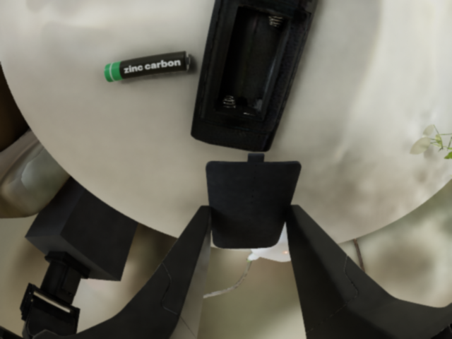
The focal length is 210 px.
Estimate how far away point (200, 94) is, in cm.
8.8
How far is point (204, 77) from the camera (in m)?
0.083
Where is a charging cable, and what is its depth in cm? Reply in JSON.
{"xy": [253, 257], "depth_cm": 20.4}
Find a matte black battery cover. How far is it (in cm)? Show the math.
Location: (244, 193)
Edge pixels: (209, 202), (292, 199)
Apparent size = √((292 − 209)² + (202 − 199)²) = 83 px
Real size ≈ 3.5 cm
Depth = focal length × real size ÷ apparent size = 210 × 3.5 ÷ 83 = 8.9 cm
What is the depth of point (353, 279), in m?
0.050
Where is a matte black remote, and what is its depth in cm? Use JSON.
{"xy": [252, 64], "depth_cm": 9.0}
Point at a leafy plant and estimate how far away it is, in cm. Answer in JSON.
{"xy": [419, 146], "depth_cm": 10.1}
